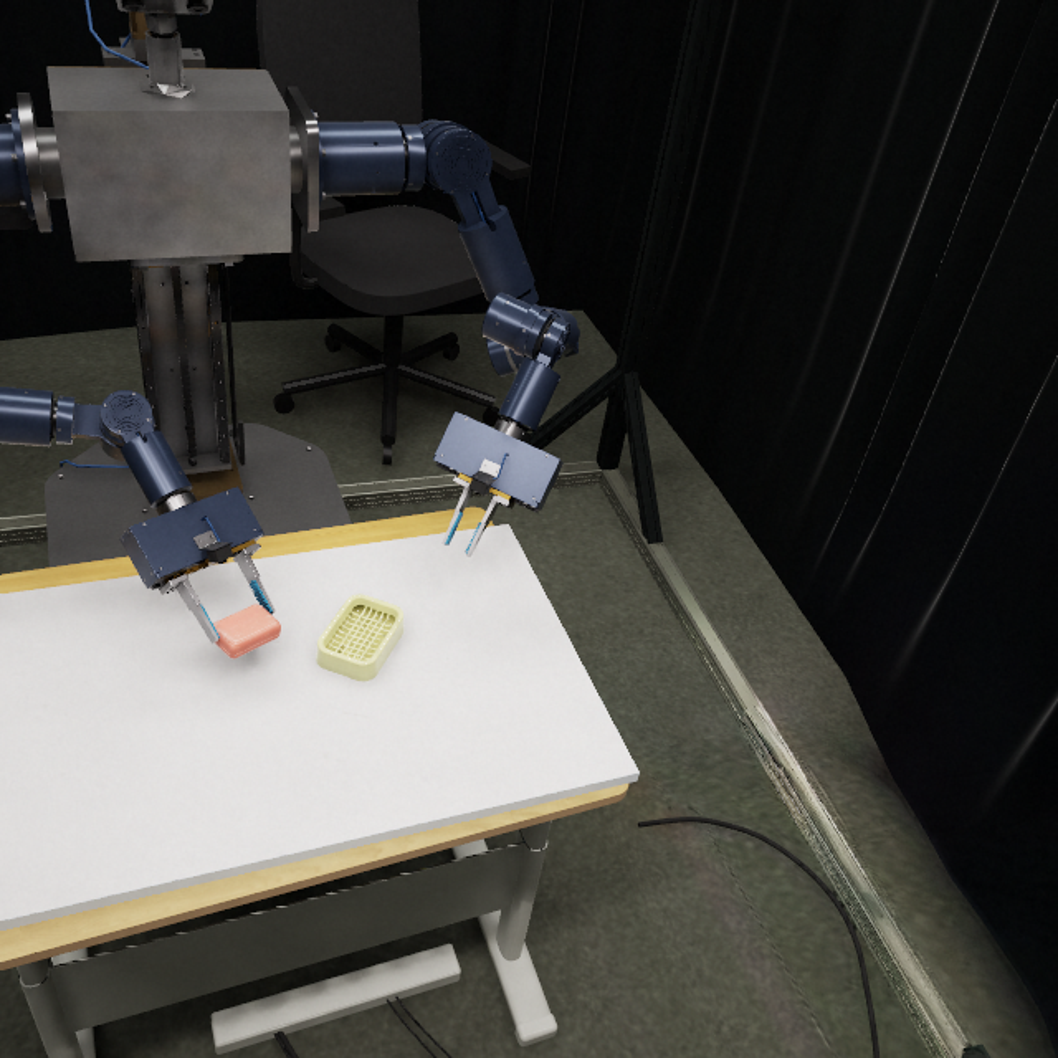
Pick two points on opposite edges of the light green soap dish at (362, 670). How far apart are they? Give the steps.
Real span ≈ 9.3 cm
Edges: (332, 619), (389, 656)
Span in the image = √((389 - 332)² + (656 - 619)²) = 68 px
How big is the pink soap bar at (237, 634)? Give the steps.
Real span ≈ 7.9 cm
Edges: (216, 645), (273, 616)
Span in the image = √((273 - 216)² + (645 - 616)²) = 64 px
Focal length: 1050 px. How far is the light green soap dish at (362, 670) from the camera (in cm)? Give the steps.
Depth = focal length · real span / span in the image = 1050 · 9.3 / 68 = 143.6 cm
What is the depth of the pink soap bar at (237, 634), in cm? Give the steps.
Depth = focal length · real span / span in the image = 1050 · 7.9 / 64 = 129.6 cm
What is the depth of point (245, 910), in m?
1.83
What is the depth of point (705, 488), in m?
2.95
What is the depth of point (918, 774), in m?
2.15
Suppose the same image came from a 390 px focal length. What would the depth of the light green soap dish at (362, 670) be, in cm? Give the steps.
Depth = focal length · real span / span in the image = 390 · 9.3 / 68 = 53.3 cm
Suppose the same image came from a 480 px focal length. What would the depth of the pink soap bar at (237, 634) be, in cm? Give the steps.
Depth = focal length · real span / span in the image = 480 · 7.9 / 64 = 59.2 cm
